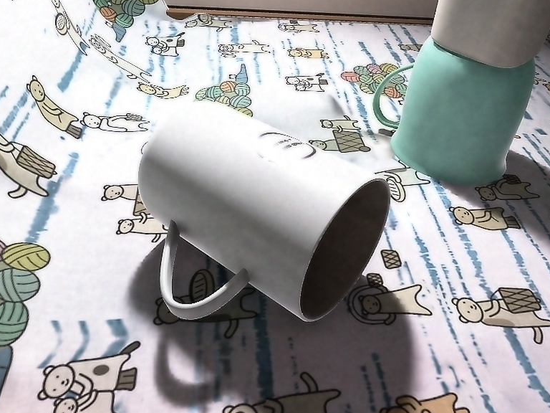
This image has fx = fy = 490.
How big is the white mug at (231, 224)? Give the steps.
True size ≈ 12.9 cm
Endpoints: (137, 181), (356, 282)
Apparent size = √((356 − 137)² + (282 − 181)²) = 241 px
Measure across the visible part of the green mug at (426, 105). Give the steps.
True size ≈ 11.7 cm
Endpoints: (374, 94), (519, 126)
Apparent size = √((519 − 374)² + (126 − 94)²) = 148 px
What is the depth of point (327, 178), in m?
0.22
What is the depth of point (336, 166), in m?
0.23
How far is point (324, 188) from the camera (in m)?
0.21
